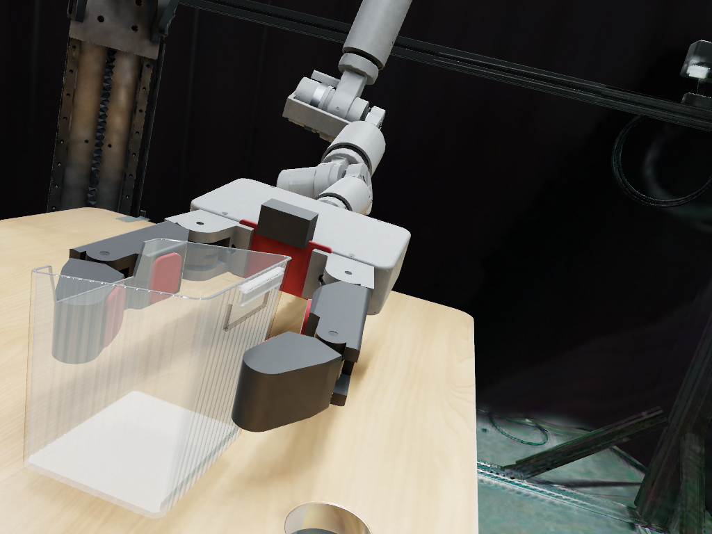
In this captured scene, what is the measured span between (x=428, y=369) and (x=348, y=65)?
55.3 cm

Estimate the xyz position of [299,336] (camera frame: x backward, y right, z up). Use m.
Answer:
(-0.348, -0.033, -0.040)

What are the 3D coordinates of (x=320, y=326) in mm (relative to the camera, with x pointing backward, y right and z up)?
(-361, -21, -36)

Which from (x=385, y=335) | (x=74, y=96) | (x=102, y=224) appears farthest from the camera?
(x=74, y=96)

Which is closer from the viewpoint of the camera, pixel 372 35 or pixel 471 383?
pixel 471 383

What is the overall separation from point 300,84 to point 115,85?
384 mm

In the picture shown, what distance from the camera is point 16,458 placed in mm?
327

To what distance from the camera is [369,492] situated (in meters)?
0.375

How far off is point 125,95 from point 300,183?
0.566 m

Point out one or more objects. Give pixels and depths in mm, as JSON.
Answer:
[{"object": "clear ribbed plastic box", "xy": [92, 380], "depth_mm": 272}]

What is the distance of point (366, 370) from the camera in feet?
1.835

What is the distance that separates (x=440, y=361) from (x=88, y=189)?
2.668 ft

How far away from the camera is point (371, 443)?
1.418 ft

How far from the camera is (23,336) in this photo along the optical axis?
0.463 metres

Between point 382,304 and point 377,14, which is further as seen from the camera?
point 377,14

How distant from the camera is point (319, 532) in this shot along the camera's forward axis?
36.2 centimetres

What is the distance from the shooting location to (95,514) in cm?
30.1

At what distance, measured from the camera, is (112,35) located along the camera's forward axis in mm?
1010
